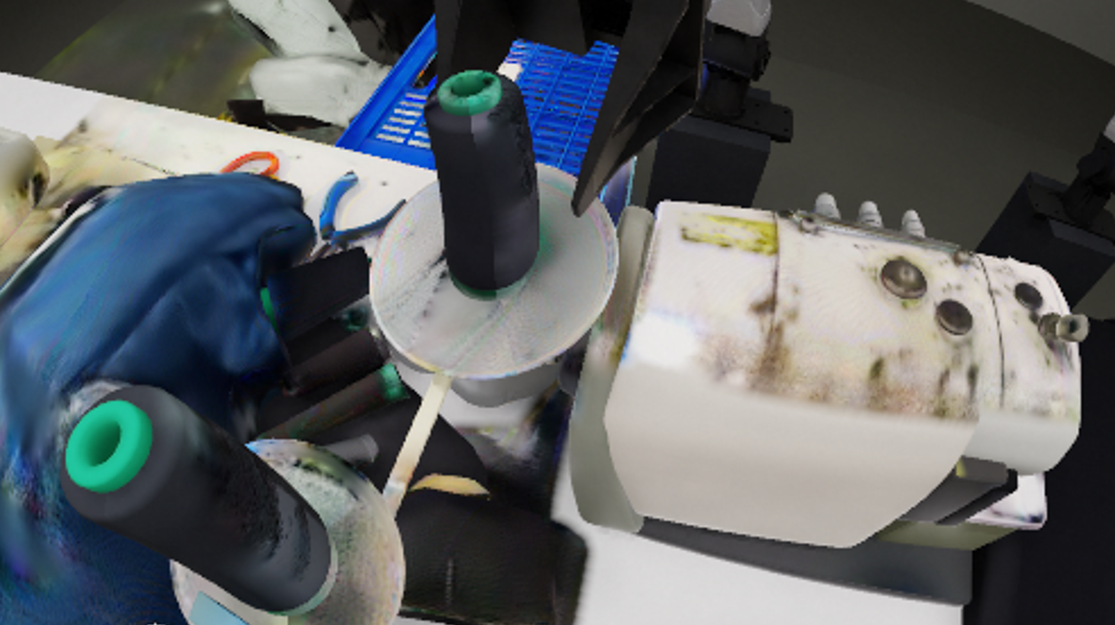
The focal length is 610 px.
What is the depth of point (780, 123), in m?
0.742
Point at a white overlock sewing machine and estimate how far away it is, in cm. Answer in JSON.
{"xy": [760, 417], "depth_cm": 27.7}
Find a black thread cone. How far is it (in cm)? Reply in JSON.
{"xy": [486, 155], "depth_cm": 22.6}
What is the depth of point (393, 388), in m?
0.458
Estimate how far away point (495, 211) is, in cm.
24.8
